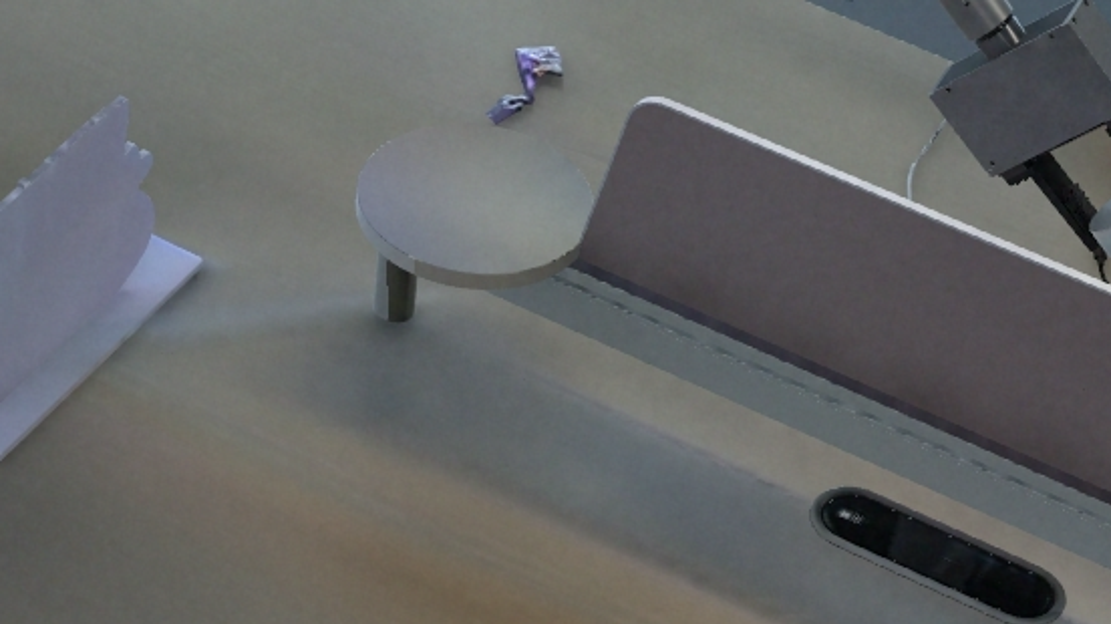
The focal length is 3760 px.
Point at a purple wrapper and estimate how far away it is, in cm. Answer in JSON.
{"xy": [540, 57], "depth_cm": 334.9}
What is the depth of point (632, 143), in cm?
285.2
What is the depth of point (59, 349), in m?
2.986
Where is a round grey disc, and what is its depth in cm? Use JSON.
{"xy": [478, 226], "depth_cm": 293.7}
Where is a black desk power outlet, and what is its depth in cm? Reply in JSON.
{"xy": [918, 560], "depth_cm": 293.8}
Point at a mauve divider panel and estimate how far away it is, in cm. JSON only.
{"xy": [725, 244], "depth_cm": 286.7}
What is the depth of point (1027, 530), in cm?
286.6
